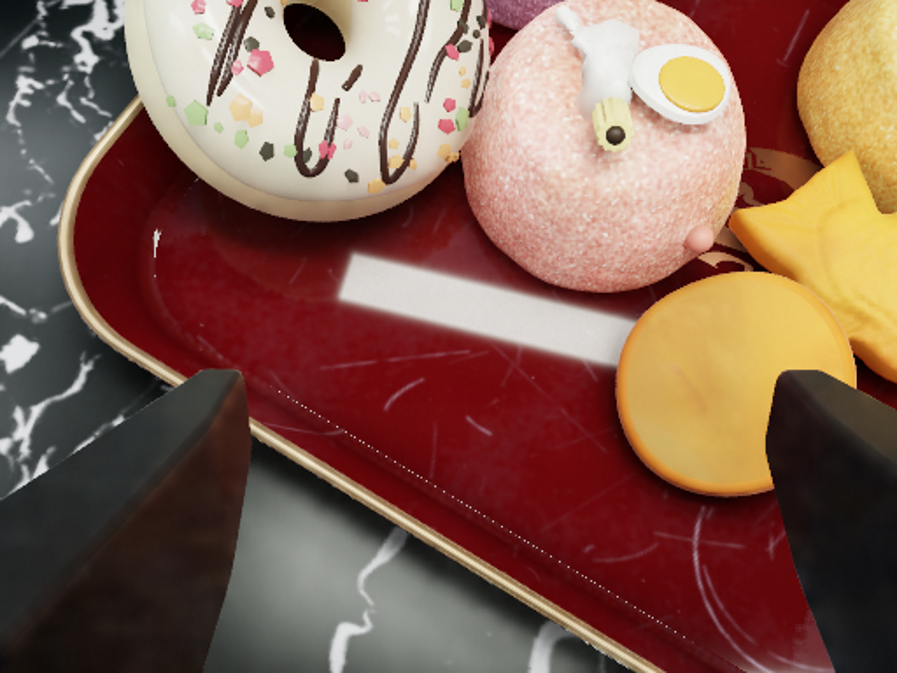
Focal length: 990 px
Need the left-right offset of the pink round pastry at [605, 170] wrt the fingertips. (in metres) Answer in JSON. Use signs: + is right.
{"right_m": 0.021}
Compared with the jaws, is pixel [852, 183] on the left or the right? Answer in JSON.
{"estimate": "right"}
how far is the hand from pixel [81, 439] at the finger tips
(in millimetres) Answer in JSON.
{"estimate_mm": 115}
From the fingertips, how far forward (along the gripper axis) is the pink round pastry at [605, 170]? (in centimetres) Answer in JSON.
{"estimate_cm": 7.5}
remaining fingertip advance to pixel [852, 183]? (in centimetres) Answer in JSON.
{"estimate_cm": 9.1}
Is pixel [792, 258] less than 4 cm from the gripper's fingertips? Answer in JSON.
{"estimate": false}
